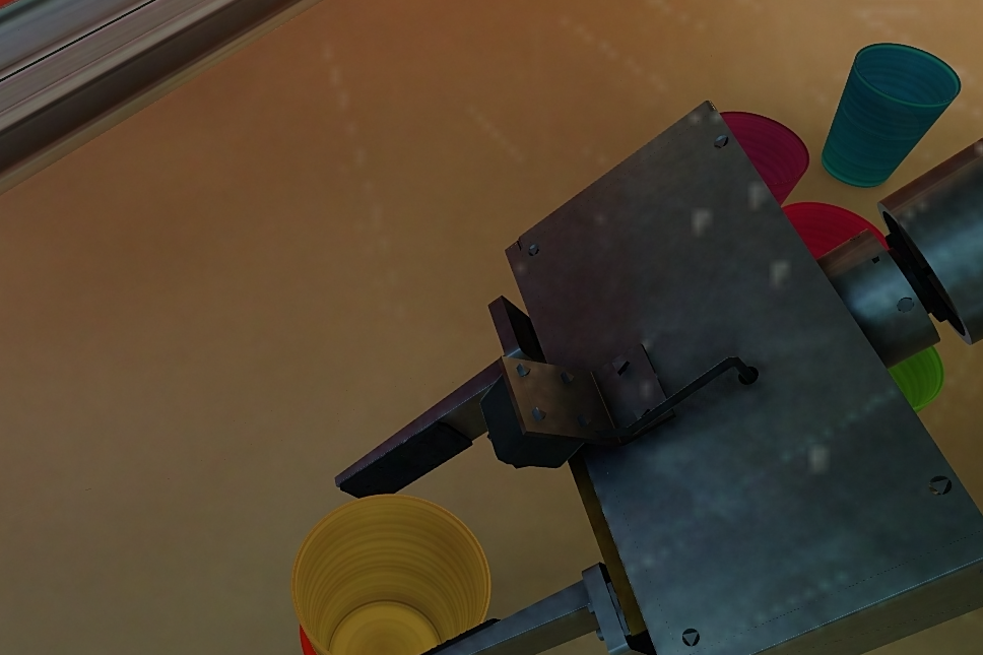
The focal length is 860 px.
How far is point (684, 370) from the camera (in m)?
0.248
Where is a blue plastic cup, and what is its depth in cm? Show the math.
Pixel: (904, 87)
Edges: (845, 83), (917, 143)
Size in pixels = sqrt((917 - 845)^2 + (143 - 83)^2) = 94 px
Physical size ≈ 6.9 cm
Depth = focal length * physical size / size in pixels = 860 * 6.9 / 94 = 63.1 cm
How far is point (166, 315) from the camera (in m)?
0.547
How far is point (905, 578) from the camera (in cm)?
19.6
